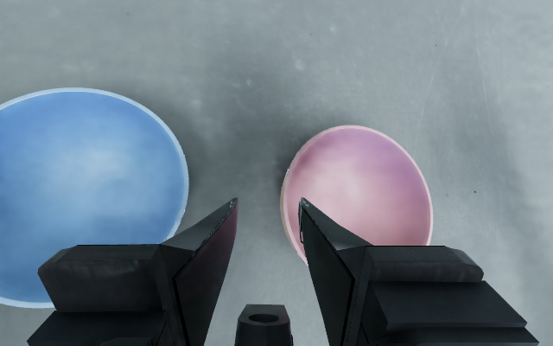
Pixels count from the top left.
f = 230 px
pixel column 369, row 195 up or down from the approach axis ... Down
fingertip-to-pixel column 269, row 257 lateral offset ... Left: 0.3 cm
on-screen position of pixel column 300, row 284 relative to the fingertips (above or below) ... Below
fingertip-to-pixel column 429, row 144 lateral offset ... Right: 22.3 cm
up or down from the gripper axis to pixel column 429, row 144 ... Down
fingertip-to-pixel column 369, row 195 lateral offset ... Right: 11.4 cm
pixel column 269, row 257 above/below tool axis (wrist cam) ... Down: 10.7 cm
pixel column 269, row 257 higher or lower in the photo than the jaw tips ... Lower
